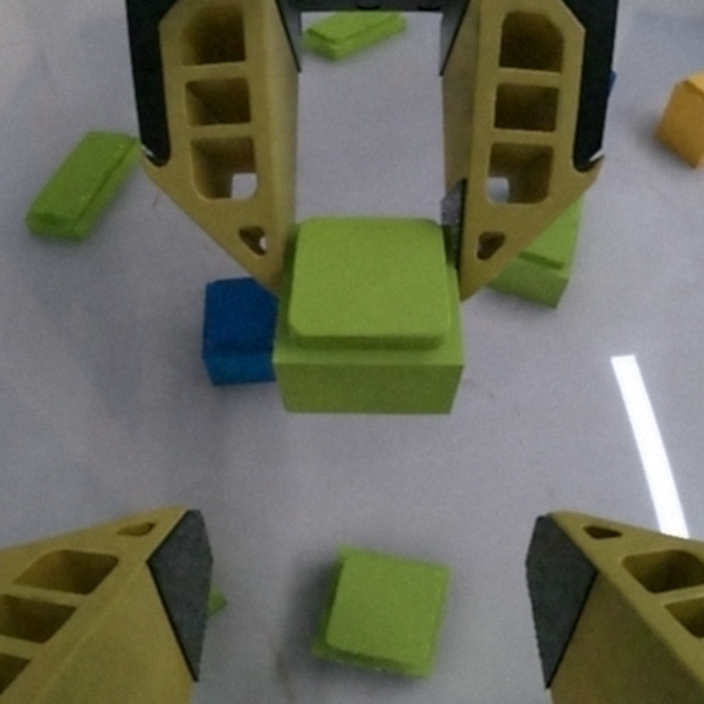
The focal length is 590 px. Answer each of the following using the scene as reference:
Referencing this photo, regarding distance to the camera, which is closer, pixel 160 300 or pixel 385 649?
pixel 385 649

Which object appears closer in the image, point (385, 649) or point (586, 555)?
point (586, 555)

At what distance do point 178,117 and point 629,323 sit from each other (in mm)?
192

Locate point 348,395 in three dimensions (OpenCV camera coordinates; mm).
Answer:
(-1, 8, 105)

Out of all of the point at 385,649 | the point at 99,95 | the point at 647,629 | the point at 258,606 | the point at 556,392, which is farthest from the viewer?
the point at 99,95

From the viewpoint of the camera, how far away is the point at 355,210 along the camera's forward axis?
0.25 meters

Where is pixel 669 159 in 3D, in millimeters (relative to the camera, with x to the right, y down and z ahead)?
(173, -104, 277)

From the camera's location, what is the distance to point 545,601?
0.277ft

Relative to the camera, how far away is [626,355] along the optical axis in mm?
212

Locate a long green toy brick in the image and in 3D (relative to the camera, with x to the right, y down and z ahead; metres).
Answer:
[102,178], at (-0.116, -0.079, 0.248)

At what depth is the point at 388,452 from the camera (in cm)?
19.2

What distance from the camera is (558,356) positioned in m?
0.21

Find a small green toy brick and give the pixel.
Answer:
(381,299)

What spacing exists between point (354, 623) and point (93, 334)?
14.8 centimetres

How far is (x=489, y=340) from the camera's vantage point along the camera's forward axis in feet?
0.71

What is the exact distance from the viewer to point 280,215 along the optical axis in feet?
0.34

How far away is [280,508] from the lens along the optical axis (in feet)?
0.60

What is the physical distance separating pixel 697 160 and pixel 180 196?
284 mm

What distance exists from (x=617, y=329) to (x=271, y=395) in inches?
5.36
